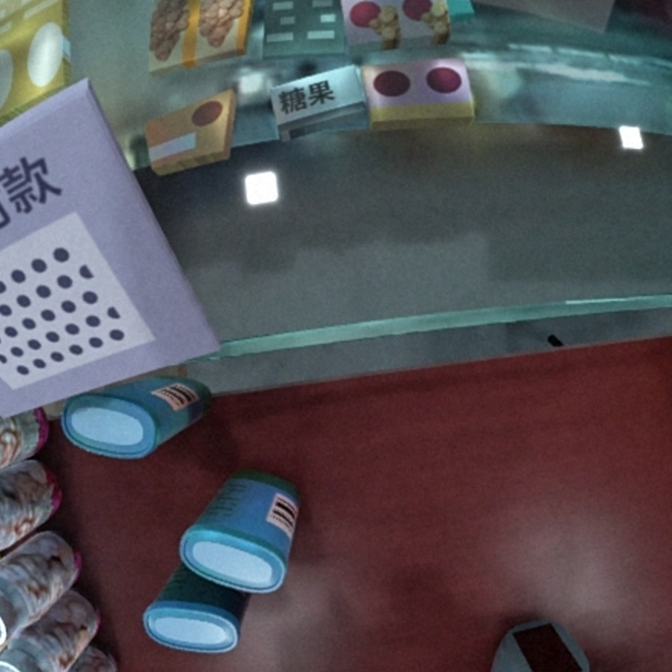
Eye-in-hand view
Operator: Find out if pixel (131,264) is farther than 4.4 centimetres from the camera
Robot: yep
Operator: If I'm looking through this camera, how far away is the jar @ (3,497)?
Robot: 17.8 centimetres
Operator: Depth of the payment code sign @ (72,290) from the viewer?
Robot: 10.9 centimetres
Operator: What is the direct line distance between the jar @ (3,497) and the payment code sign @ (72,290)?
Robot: 14.5 centimetres
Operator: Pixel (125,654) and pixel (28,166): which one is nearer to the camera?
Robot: pixel (28,166)
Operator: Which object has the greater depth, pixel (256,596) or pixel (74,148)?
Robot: pixel (256,596)
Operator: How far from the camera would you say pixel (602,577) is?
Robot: 22.8 centimetres
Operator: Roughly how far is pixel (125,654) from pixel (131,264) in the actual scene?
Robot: 26.6 centimetres
